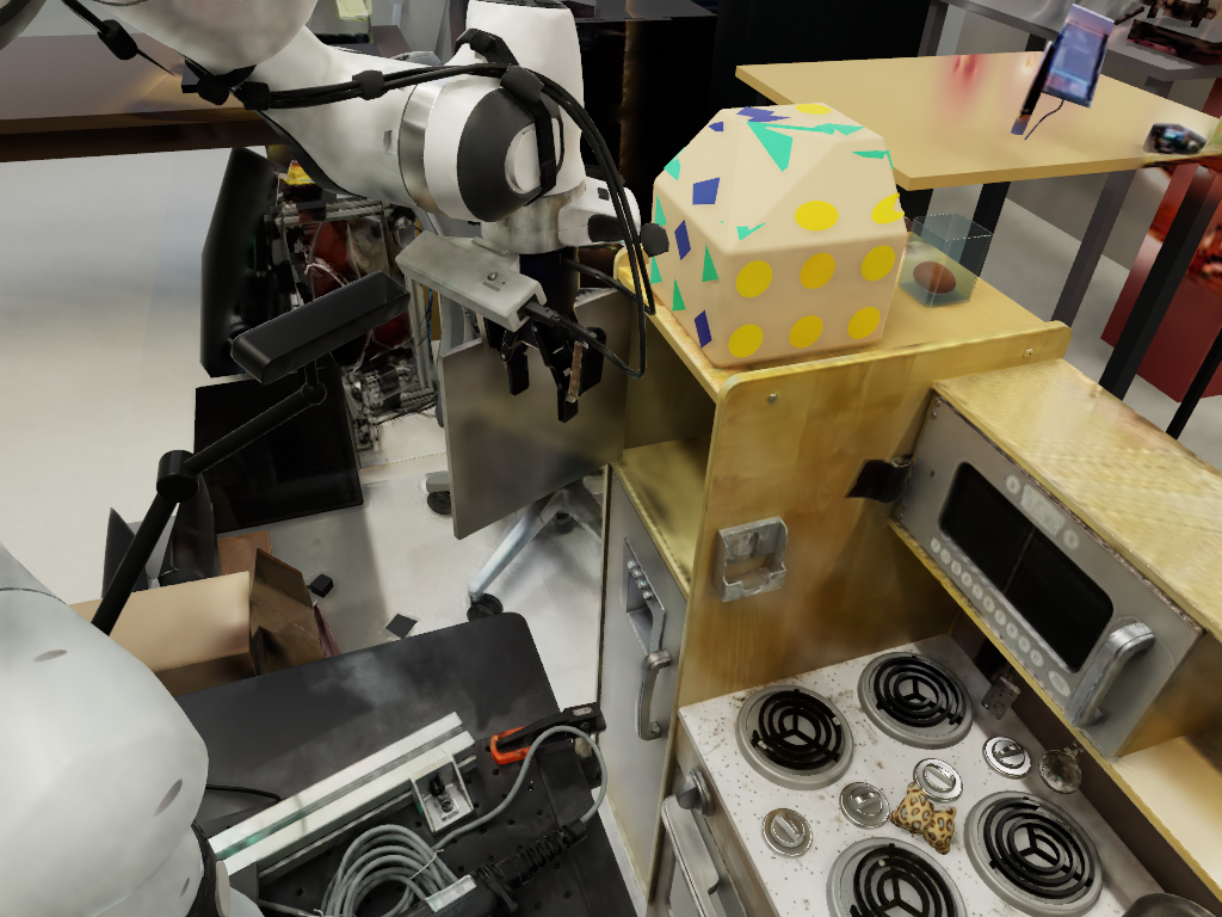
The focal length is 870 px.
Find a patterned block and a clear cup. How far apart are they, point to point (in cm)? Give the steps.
Patterned block: at (833, 229), depth ≈ 75.4 cm
Clear cup: at (944, 264), depth ≈ 87.8 cm
Difference across the image ≈ 14.4 cm
Depth difference = 87.8 - 75.4 = 12.4 cm
Distance = sqrt(difference across the image^2 + depth difference^2) = sqrt(14.4^2 + 12.4^2) = 19.0 cm
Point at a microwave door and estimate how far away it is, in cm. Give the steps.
Pixel: (1060, 625)
Edge pixels: (910, 475), (1161, 697)
Apparent span = sqrt((1161 - 910)^2 + (697 - 475)^2) = 335 px
Real span ≈ 30.4 cm
Depth = focal length * real span / apparent span = 870 * 30.4 / 335 = 78.9 cm
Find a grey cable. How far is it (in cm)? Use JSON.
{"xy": [349, 886], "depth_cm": 68.0}
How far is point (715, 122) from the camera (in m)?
0.828
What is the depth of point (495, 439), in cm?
93.3
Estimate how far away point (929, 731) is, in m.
1.016
